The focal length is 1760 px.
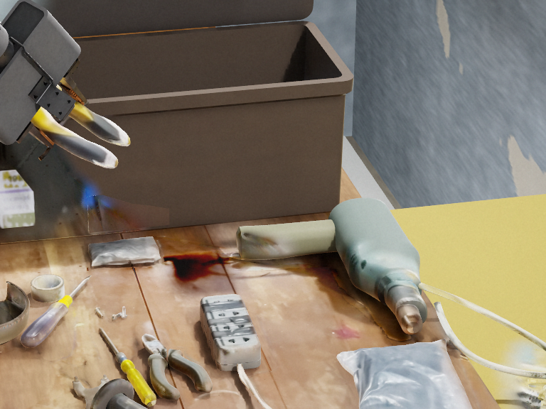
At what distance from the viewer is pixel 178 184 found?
2232 mm

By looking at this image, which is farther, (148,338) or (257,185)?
(257,185)

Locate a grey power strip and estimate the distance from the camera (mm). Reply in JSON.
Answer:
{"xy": [218, 316], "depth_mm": 2006}

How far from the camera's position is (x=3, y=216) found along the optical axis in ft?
7.207

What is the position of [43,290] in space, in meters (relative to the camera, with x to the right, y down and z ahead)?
(-0.272, 0.101, 2.080)

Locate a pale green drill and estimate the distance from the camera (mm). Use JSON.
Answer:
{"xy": [367, 264], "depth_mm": 2076}

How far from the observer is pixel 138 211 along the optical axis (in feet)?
7.335

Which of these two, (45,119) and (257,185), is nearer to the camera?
(45,119)

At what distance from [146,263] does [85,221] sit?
0.109m

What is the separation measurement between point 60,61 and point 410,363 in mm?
506

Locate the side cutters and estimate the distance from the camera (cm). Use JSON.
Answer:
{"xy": [155, 366], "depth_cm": 193.0}

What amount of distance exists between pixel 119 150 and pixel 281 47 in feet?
1.073

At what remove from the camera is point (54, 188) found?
2194mm

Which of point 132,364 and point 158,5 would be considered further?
point 158,5

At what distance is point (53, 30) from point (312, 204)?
53.0 centimetres

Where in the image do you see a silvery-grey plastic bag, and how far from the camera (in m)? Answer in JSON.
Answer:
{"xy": [141, 251], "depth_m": 2.183}

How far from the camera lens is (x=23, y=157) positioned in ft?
7.105

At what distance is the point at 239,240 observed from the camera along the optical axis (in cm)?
216.8

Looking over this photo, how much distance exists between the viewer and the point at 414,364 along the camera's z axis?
192.4 centimetres

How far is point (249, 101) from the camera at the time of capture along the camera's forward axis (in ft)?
7.198

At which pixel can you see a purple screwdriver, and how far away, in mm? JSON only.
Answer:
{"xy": [40, 331], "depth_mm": 1992}

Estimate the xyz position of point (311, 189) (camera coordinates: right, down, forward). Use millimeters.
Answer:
(50, -20, 2282)
